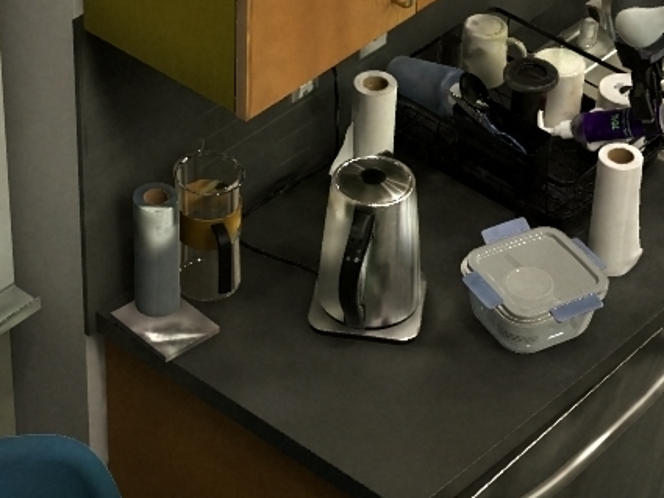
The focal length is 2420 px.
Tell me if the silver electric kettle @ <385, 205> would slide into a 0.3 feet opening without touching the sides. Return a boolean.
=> false
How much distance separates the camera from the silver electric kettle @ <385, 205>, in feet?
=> 11
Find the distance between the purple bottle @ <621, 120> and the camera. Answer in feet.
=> 12
